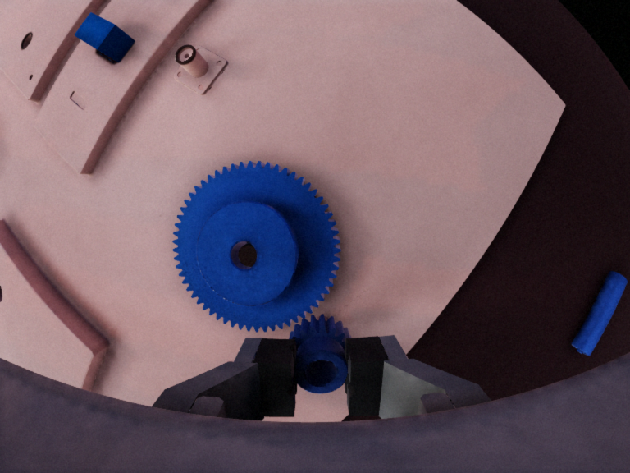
**Question:** Could you estimate how far the surface at x=315, y=90 is from the camera?
**Answer:** It's about 108 millimetres away.

**Question:** Looking at this photo, is the blue thin rod at x=586, y=346 or the small blue toothed cylinder at x=324, y=369 farther from where the picture was taken?
**Answer:** Probably the blue thin rod.

**Question:** Camera-to-surface at x=100, y=87 range?
**Answer:** Close to 98 millimetres.

**Question:** What is the depth value of the surface at x=372, y=164?
**Answer:** It's about 111 millimetres away.

**Question:** is the camera less than 200 millimetres away from the surface at x=136, y=181
**Answer:** Yes.

**Question:** What is the distance between the camera and the surface at x=527, y=206?
**Answer:** Around 119 millimetres.

**Question:** Need depth of the surface at x=370, y=319 from the camera.
**Answer:** 118 millimetres, roughly.

**Question:** Can you tell how far the surface at x=192, y=43 is from the camera?
**Answer:** 105 millimetres from the camera.

